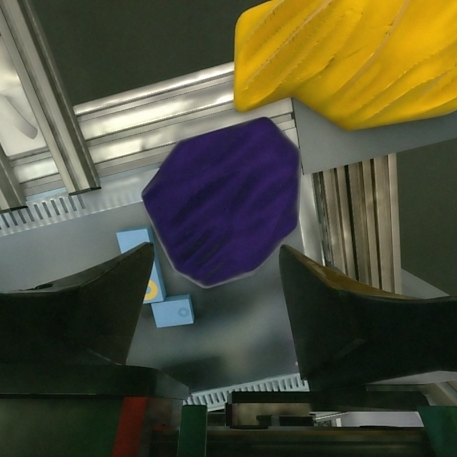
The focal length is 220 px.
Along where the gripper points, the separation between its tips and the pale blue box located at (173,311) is 1.0 inches.
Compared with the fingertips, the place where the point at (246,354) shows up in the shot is lower.
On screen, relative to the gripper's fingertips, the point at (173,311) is lower.
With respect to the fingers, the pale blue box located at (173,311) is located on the left.
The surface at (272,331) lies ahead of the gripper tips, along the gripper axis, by 0.4 inches.
